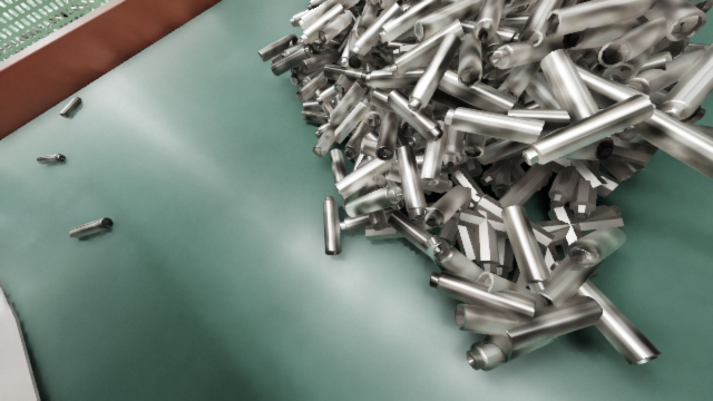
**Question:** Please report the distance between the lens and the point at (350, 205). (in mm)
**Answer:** 78

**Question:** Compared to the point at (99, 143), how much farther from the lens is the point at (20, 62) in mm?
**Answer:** 35

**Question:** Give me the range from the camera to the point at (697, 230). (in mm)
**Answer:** 64

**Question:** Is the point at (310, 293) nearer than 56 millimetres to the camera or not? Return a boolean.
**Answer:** false

